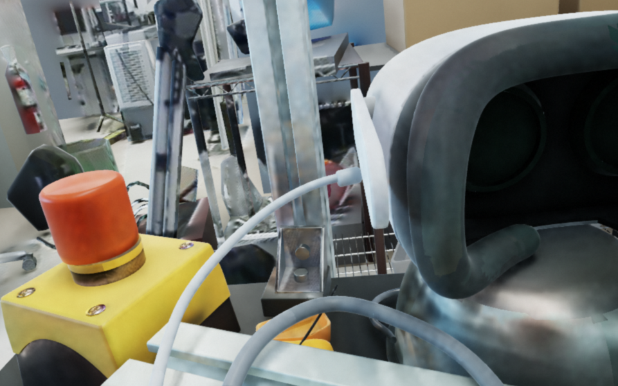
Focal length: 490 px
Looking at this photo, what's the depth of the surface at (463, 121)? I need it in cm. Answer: I'd estimate 14.0 centimeters.
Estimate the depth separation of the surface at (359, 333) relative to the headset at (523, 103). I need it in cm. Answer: Just about 5.1 centimeters.
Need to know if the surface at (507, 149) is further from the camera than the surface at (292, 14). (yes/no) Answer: no
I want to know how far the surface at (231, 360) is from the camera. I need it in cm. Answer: Its depth is about 17.1 centimeters.
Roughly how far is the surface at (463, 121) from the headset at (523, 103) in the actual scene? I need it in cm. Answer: Looks like 8.4 centimeters.
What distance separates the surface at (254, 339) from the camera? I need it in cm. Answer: 15.9 centimeters, roughly.
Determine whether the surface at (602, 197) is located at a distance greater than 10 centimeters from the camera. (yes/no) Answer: yes
